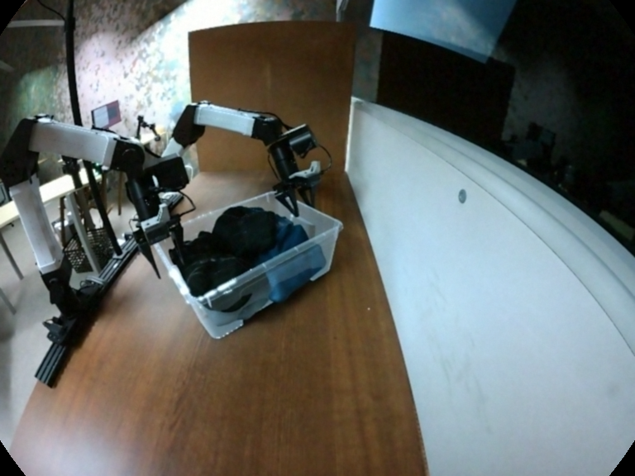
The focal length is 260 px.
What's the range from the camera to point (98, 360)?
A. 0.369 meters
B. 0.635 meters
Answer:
A.
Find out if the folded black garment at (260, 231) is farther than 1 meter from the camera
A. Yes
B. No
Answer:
B.
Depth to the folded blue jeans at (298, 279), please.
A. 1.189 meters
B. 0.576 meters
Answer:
B.
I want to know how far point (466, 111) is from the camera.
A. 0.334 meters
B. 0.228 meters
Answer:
A.
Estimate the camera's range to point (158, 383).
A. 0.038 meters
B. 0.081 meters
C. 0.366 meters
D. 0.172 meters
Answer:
C.
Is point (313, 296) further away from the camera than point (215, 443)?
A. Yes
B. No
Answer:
A.
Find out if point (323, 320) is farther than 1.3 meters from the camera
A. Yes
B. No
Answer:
B.
